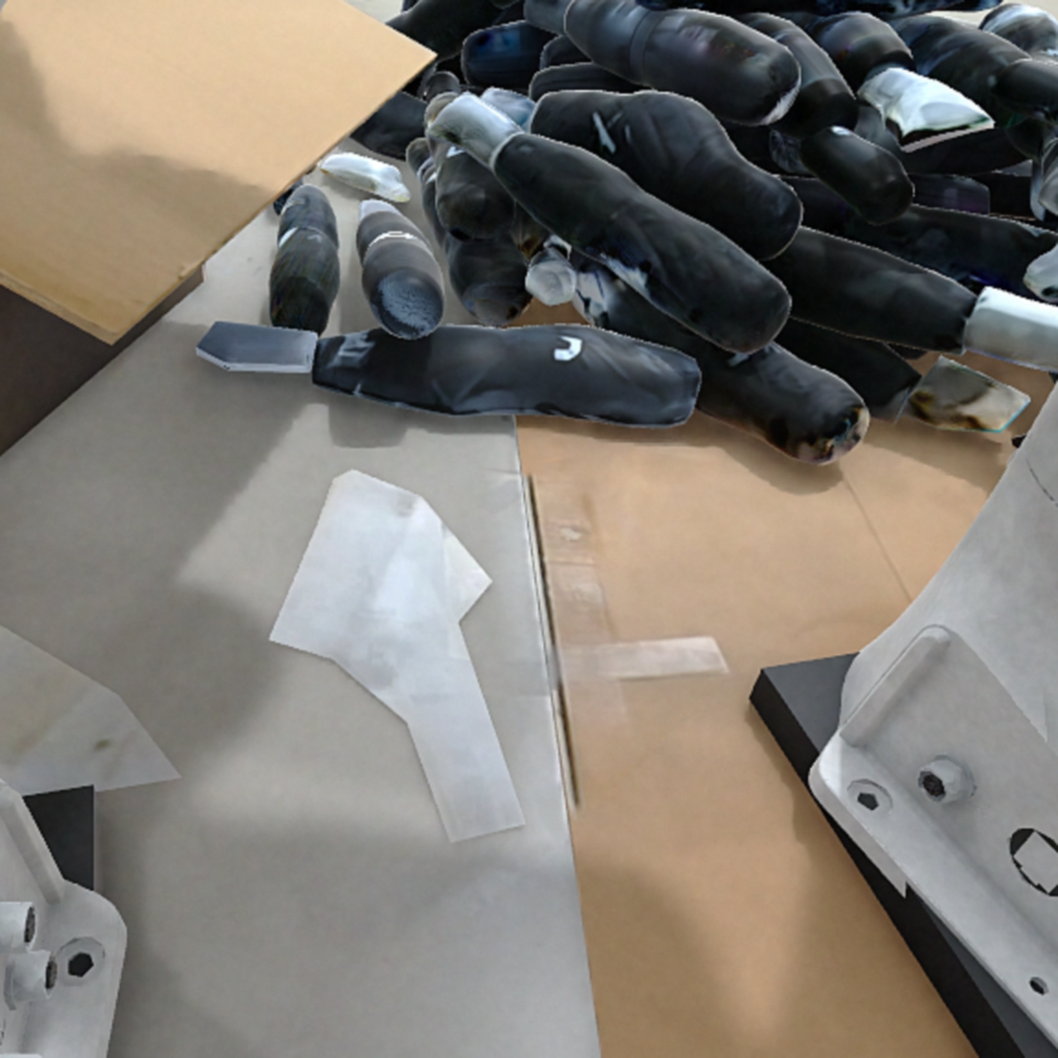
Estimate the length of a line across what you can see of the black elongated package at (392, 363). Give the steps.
Physical size ≈ 32.3 cm
Edge pixels: (196, 351), (701, 382)
Size in the image = √((701 - 196)² + (382 - 351)²) = 506 px
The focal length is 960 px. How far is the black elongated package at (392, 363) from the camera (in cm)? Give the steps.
Distance from the camera = focal length × physical size / size in the image = 960 × 32.3 / 506 = 61.3 cm
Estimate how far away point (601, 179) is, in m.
0.613
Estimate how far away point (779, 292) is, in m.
0.566
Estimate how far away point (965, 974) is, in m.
0.330
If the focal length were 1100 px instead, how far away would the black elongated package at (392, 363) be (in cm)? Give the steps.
Distance from the camera = focal length × physical size / size in the image = 1100 × 32.3 / 506 = 70.2 cm
